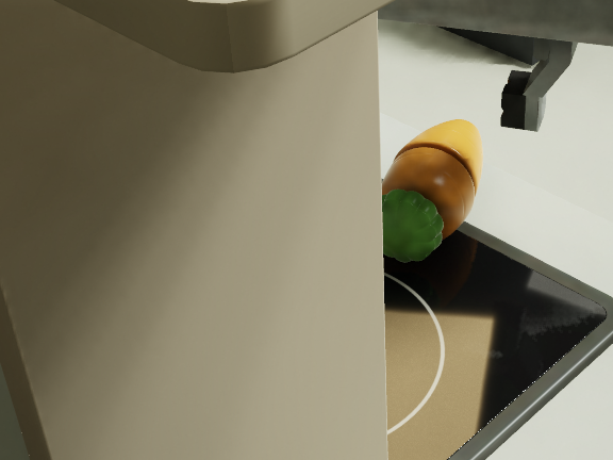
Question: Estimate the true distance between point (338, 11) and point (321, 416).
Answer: It comes to 18.3 centimeters.

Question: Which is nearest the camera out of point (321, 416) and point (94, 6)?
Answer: Point (94, 6), I think.

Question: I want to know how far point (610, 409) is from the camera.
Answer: Its depth is about 42.4 centimeters.

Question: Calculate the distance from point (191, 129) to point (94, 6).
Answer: ~8.8 centimeters

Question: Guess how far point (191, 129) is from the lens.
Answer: Close to 21.9 centimeters.

